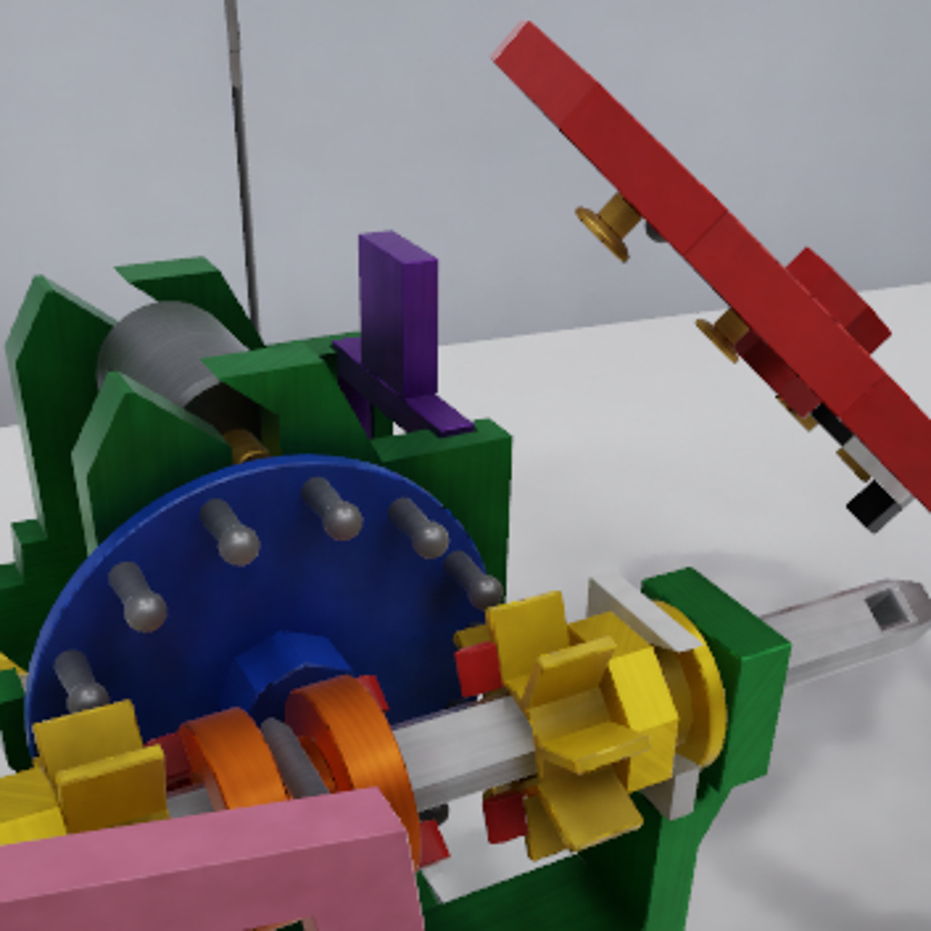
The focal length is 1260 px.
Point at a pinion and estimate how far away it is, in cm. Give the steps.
Position in the image: (610, 681)
Edges: (579, 620), (618, 835)
Size in pixels = √((618 − 579)² + (835 − 620)²) = 219 px
Physical size ≈ 3.0 cm
Distance from the camera = focal length × physical size / size in pixels = 1260 × 3.0 / 219 = 17.3 cm
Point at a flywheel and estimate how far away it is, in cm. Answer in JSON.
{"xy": [826, 328], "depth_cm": 19.0}
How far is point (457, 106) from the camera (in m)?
0.527
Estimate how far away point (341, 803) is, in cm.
13.5
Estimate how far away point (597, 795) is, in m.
0.171
